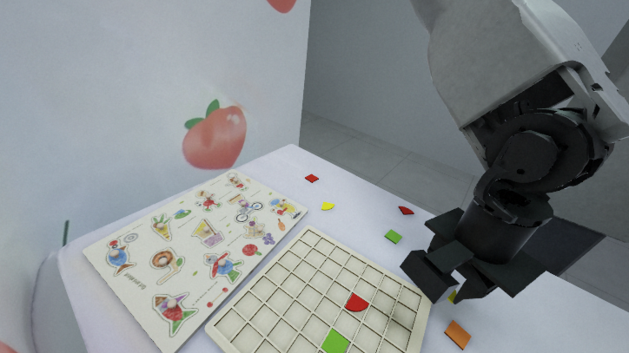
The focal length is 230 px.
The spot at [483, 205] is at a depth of 21.3 centimeters.
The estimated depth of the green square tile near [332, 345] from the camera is 27.2 centimeters.
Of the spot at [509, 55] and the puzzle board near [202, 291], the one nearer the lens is the spot at [509, 55].
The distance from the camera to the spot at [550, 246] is 51.5 centimeters.
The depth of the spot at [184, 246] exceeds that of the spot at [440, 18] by 11.8 centimeters.
